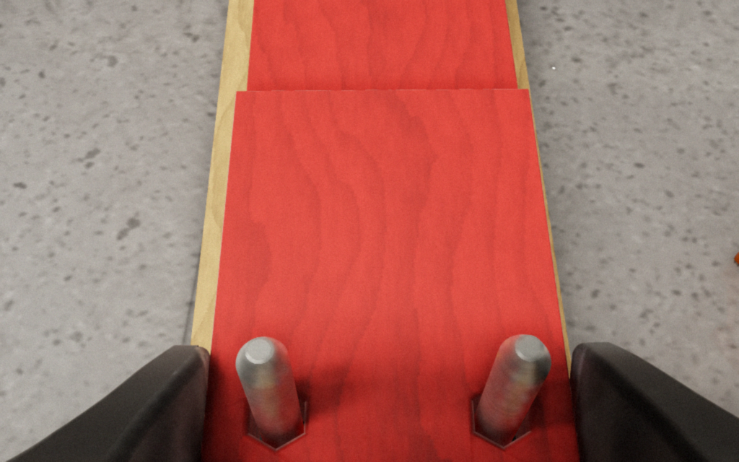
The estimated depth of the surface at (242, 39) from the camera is 225 mm.
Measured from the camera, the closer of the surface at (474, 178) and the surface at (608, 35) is the surface at (474, 178).
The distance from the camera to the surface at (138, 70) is 231 mm.
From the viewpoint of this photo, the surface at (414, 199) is 140 mm away.
